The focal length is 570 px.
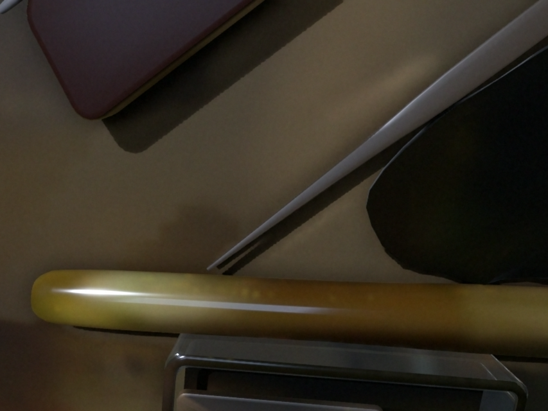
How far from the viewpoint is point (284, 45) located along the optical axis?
0.112 metres

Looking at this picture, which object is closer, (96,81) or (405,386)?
(96,81)

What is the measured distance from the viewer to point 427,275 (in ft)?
0.409

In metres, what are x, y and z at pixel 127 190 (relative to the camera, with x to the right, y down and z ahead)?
(-0.030, -0.003, 0.118)

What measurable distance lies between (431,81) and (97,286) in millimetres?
78

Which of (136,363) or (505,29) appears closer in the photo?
(505,29)

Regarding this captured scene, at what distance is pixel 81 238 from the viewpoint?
4.75 inches

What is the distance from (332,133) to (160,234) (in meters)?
0.042

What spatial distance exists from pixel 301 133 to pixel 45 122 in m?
0.052

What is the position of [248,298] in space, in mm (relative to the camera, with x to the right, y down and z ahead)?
(-5, 19, 113)

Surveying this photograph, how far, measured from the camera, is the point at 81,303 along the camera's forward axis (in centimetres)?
11.3

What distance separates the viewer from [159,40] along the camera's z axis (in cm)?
9.9

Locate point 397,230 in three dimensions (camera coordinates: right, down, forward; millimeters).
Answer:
(25, 5, 116)

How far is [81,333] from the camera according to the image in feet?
0.413

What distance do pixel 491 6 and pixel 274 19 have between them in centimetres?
4.3

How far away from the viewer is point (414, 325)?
0.113 m

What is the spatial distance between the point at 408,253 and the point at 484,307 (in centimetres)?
1.8

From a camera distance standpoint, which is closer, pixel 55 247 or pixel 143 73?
pixel 143 73

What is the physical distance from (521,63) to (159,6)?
0.228 feet

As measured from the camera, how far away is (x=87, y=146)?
0.116 metres

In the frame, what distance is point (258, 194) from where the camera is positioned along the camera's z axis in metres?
0.119
